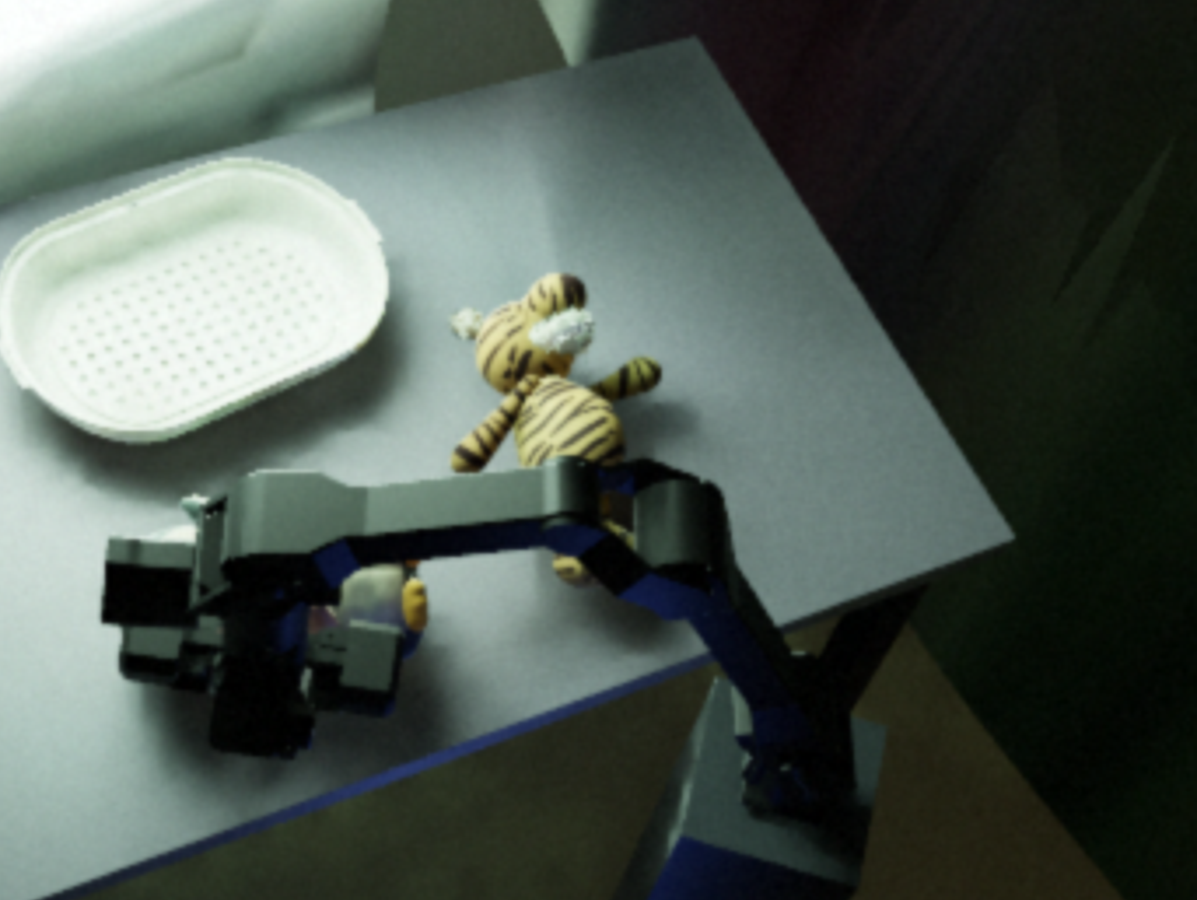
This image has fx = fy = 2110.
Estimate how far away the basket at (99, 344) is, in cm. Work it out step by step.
Actual size ≈ 32.2 cm
Opposite edges: (10, 370), (373, 225)
Apparent size = sqrt((373 - 10)^2 + (370 - 225)^2) = 391 px
Depth = focal length * actual size / apparent size = 2110 * 32.2 / 391 = 173.8 cm
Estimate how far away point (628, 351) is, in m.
1.804
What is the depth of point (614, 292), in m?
1.834
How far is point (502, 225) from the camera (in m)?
1.849
